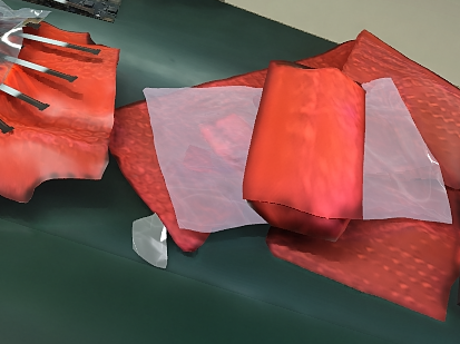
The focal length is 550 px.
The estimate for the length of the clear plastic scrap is 3.3 cm.
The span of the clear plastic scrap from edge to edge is 2.2 cm.
